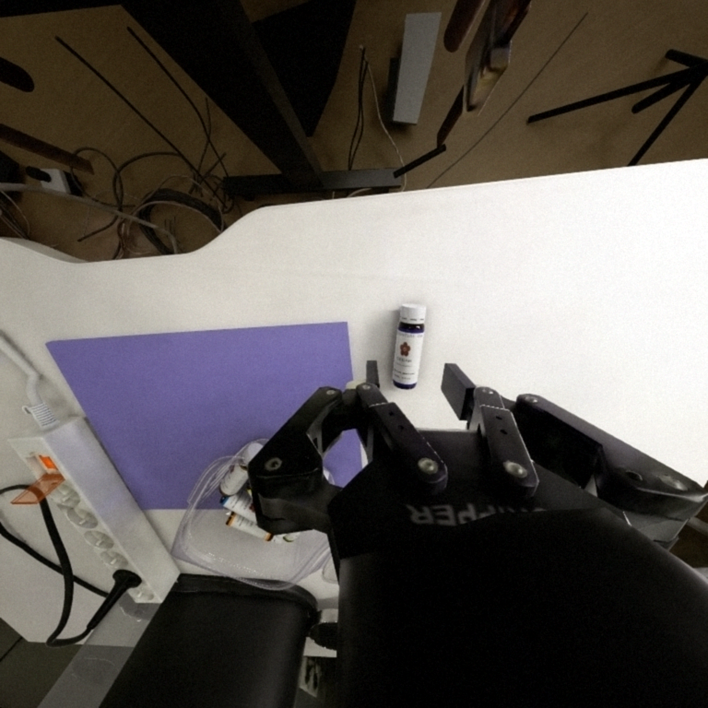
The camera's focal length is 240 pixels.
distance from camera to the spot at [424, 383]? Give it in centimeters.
24.8

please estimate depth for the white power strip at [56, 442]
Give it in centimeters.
26.4

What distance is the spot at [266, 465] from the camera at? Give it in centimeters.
7.6

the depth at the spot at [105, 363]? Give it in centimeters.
25.9

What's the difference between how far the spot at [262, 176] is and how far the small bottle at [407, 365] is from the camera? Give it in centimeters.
52.1

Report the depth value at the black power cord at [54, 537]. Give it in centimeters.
26.1

